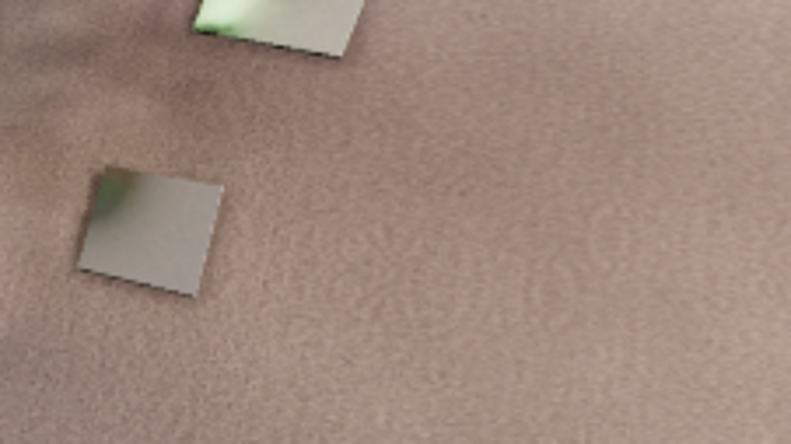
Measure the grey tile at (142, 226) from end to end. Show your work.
Actual span ≈ 9.0 cm
Edges: (91, 214), (209, 242)
Apparent span = sqrt((209 - 91)^2 + (242 - 214)^2) = 121 px
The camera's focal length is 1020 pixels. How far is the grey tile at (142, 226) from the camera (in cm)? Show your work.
Distance from the camera = focal length * actual span / apparent span = 1020 * 9.0 / 121 = 75.9 cm
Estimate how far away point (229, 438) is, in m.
0.68
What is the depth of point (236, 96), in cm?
77.8
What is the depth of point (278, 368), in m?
0.70
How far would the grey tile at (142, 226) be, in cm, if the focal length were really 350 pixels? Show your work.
Distance from the camera = focal length * actual span / apparent span = 350 * 9.0 / 121 = 26.0 cm
